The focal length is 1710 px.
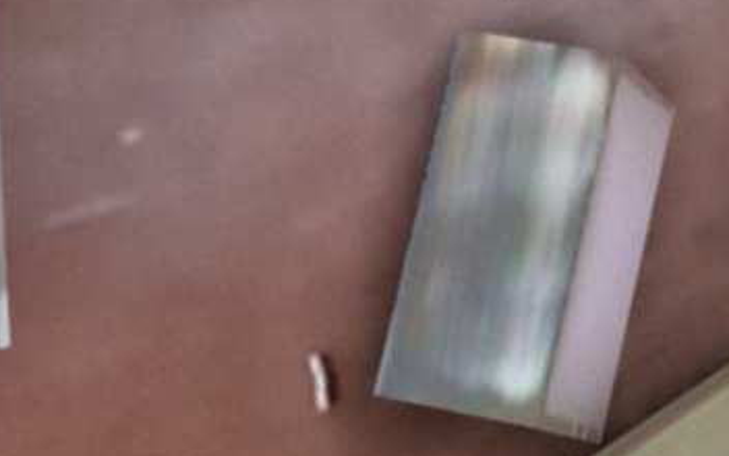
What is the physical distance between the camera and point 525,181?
25.3 centimetres

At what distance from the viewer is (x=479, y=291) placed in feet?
0.830

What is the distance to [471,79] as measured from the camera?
258 mm

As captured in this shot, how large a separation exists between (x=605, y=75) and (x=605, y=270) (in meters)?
0.032

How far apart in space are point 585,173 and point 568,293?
1.8cm

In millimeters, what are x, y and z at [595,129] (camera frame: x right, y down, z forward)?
(34, -14, 250)

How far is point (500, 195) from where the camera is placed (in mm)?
254

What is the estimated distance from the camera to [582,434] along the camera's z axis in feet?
0.883

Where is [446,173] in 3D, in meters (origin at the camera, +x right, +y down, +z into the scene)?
(0.012, -0.008, 0.258)

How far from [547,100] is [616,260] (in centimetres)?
3.1

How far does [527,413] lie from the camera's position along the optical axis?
9.75 inches

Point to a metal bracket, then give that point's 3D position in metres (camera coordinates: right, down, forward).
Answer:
(522,144), at (0.024, -0.012, 0.254)

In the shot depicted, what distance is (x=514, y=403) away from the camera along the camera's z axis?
0.815ft

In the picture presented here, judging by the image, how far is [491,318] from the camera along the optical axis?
0.252 meters
